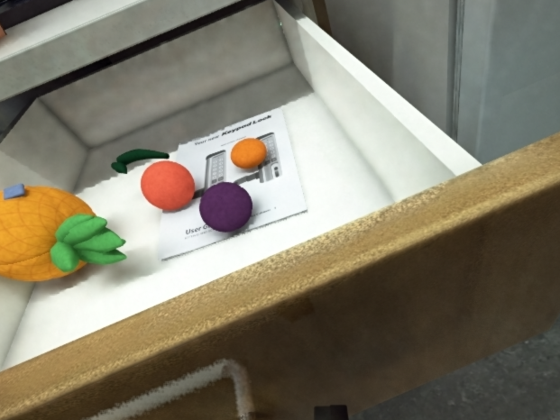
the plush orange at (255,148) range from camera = 34.5 centimetres
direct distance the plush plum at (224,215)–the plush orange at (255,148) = 10.0 centimetres
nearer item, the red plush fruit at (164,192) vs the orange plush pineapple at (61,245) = the orange plush pineapple
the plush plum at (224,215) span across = 4.7 centimetres
